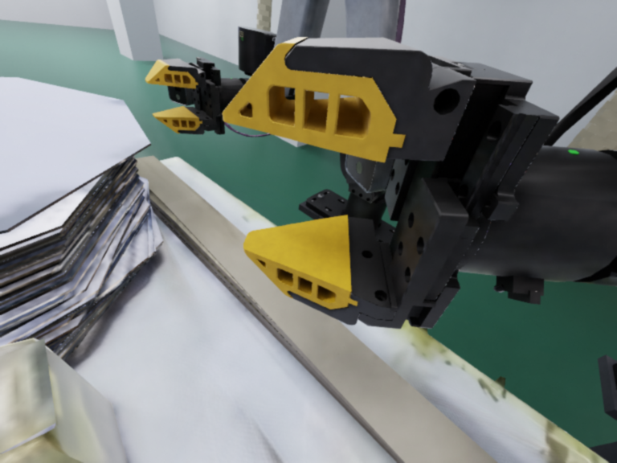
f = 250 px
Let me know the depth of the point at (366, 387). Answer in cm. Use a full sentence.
The depth of the point at (366, 387) is 22.0 centimetres.
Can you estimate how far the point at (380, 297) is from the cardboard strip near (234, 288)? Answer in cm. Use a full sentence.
The estimated distance from the point at (380, 297) to the cardboard strip near (234, 288) is 21.0 centimetres.
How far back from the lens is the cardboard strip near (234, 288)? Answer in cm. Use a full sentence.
Measured from the camera, the cardboard strip near (234, 288) is 28.7 centimetres away.
